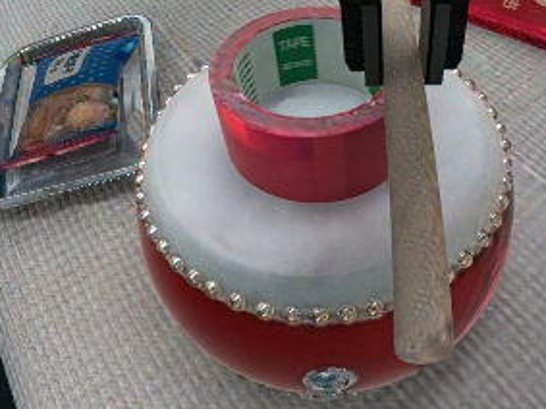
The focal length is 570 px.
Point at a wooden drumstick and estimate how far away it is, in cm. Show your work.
Position in the image: (406, 105)
Endpoints: (386, 143), (433, 141)
Span in pixels = √((433 - 386)² + (143 - 141)²) = 47 px
Real span ≈ 1.5 cm
Distance from the camera = focal length · real span / span in pixels = 570 · 1.5 / 47 = 18.2 cm
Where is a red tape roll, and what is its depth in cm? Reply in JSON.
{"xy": [348, 172], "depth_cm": 27.0}
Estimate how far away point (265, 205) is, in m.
0.291
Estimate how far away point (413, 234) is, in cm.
15.2
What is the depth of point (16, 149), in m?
0.526
